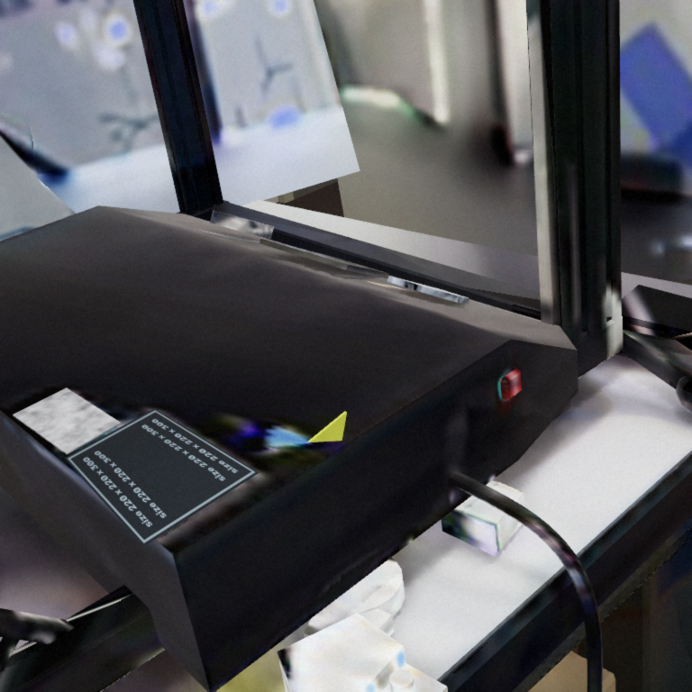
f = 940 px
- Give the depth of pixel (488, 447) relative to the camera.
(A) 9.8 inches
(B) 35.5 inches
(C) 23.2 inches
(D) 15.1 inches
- D
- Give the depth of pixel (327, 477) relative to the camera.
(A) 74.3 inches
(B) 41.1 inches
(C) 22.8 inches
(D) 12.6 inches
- D
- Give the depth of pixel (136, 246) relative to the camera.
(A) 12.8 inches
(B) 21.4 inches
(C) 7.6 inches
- B
